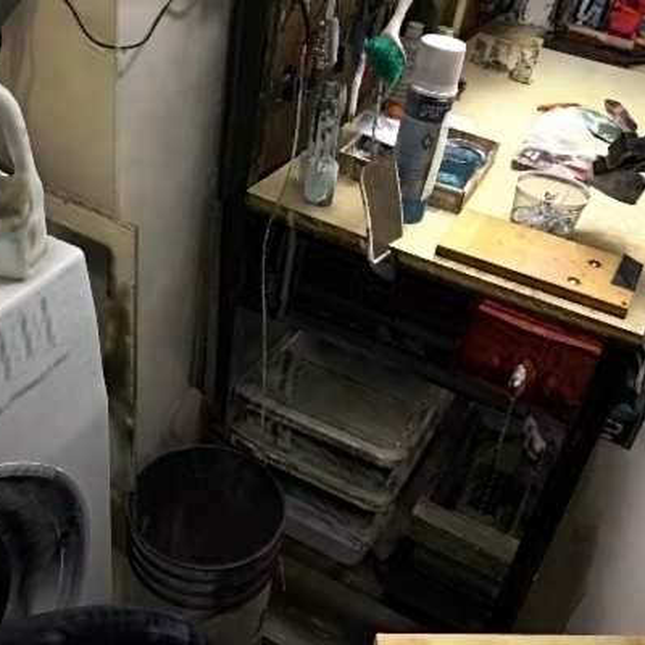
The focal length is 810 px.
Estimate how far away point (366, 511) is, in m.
1.442
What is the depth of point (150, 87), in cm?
99.9
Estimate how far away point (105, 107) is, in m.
0.966
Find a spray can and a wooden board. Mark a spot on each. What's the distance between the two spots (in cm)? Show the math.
Spray can: at (416, 155), depth: about 113.8 cm
Wooden board: at (595, 274), depth: about 110.1 cm
Offset in the image plane: about 29.1 cm
Depth offset = 113.8 - 110.1 = 3.7 cm
Straight-line distance = sqrt(offset in the image plane^2 + depth offset^2) = sqrt(29.1^2 + 3.7^2) = 29.3 cm
